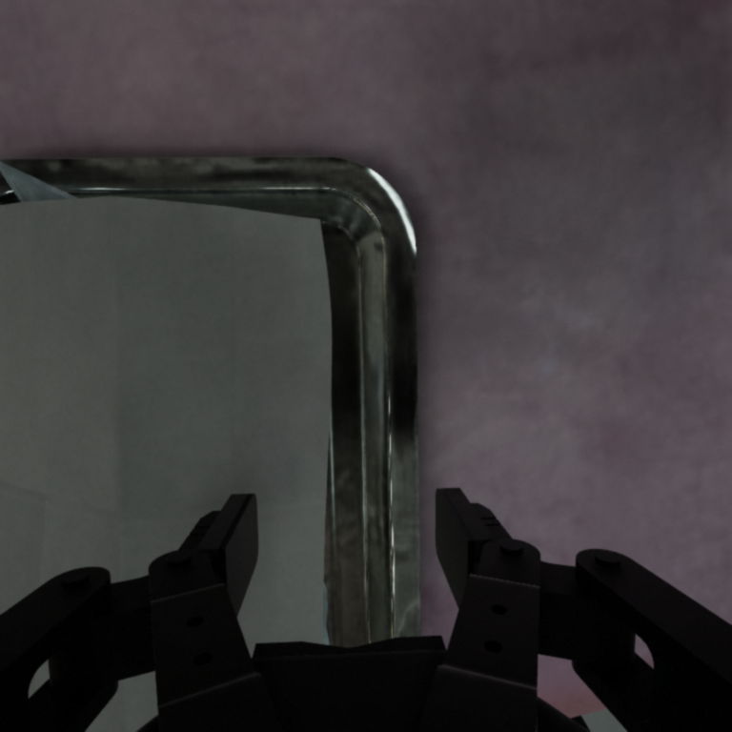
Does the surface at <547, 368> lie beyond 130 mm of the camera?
Yep

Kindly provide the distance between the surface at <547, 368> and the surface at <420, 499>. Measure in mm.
84 mm

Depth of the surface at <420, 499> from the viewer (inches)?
8.9 in

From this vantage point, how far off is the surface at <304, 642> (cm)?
8.0 cm

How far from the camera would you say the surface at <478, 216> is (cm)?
21.3 cm

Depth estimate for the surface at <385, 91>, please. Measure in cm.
20.5 cm

